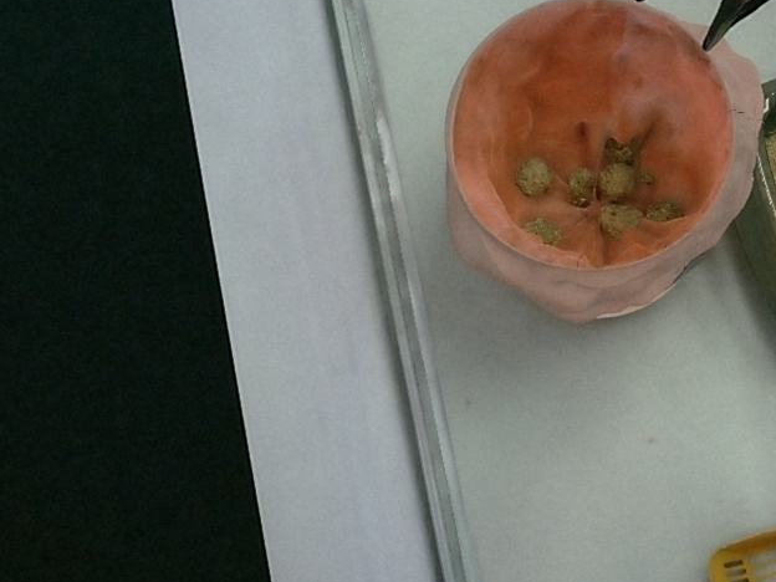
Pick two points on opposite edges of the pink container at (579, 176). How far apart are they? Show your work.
Physical size ≈ 26.5 cm
Endpoints: (515, 290), (672, 13)
Size in the image = √((672 - 515)² + (290 - 13)²) = 318 px
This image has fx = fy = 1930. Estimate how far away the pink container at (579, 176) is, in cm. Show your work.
Distance = focal length · physical size / size in the image = 1930 · 26.5 / 318 = 160.8 cm
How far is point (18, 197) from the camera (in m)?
2.602
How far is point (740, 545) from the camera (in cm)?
170.4
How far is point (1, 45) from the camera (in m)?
2.664
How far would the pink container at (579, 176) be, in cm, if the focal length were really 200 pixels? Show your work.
Distance = focal length · physical size / size in the image = 200 · 26.5 / 318 = 16.7 cm
